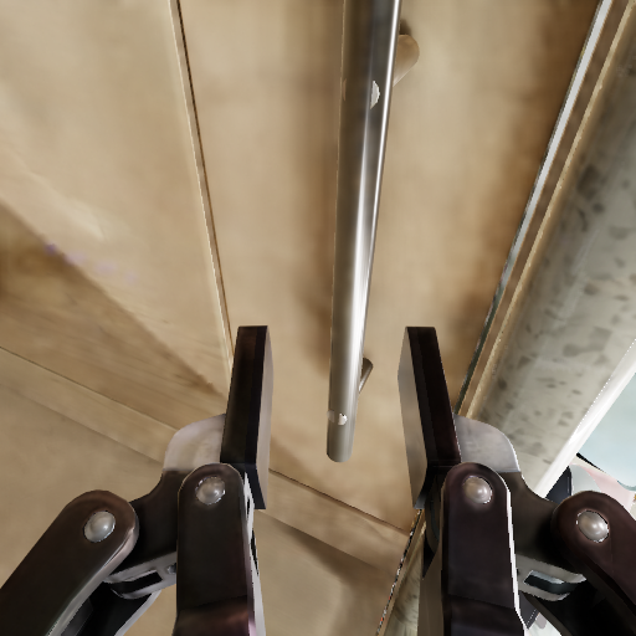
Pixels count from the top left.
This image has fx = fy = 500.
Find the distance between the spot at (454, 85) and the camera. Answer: 13.5 centimetres, roughly.
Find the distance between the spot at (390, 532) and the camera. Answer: 32.7 centimetres, roughly.
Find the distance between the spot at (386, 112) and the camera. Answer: 11.9 centimetres, roughly.
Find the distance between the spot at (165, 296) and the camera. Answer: 26.3 centimetres, roughly.
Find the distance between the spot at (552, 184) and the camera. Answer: 14.1 centimetres, roughly.
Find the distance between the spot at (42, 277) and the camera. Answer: 31.0 centimetres, roughly.
